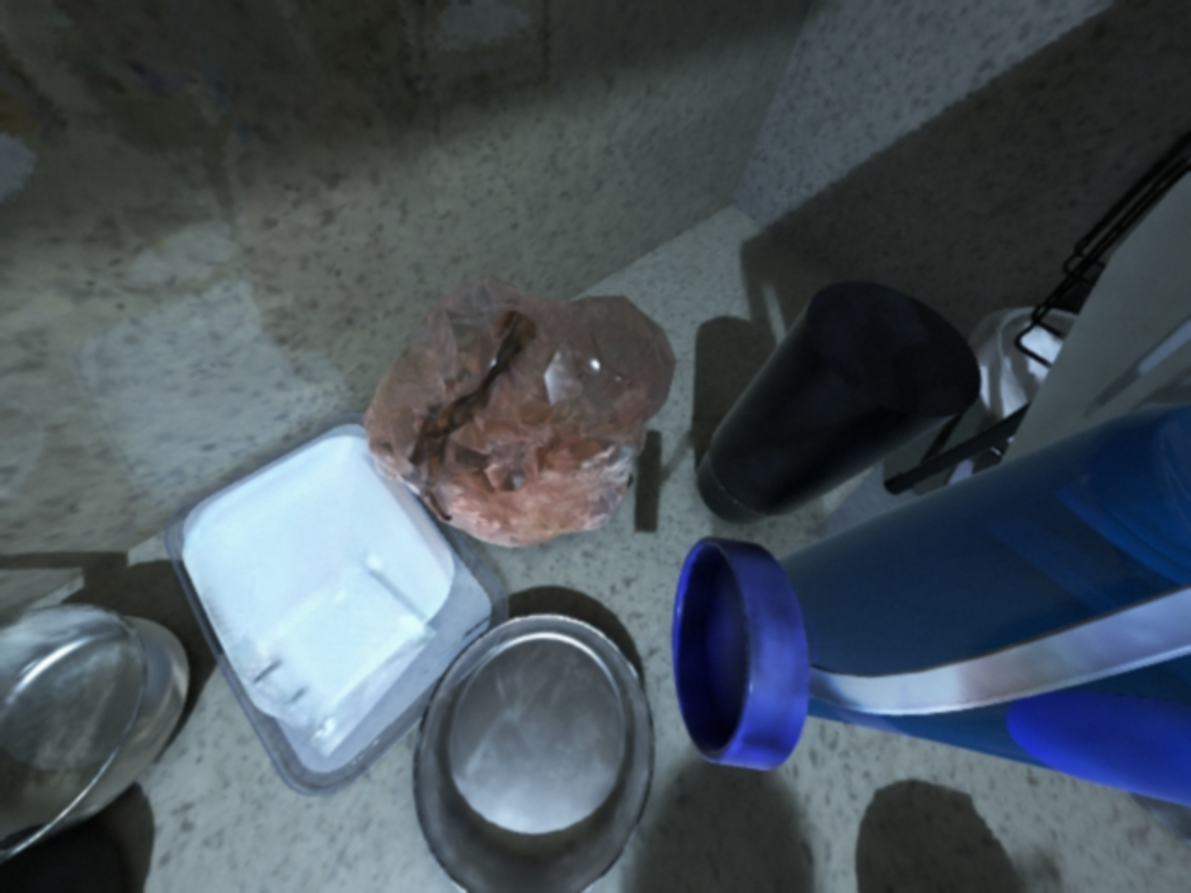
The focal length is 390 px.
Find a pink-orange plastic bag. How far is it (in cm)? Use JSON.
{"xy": [514, 430], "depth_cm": 20.6}
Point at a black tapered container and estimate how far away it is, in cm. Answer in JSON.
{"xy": [808, 423], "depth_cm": 19.6}
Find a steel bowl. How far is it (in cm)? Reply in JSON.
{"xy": [546, 784], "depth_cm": 23.0}
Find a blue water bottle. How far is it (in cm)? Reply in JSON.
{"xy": [1083, 652], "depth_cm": 7.1}
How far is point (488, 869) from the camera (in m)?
0.203
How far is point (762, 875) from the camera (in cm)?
22.2
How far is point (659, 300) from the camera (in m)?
0.446
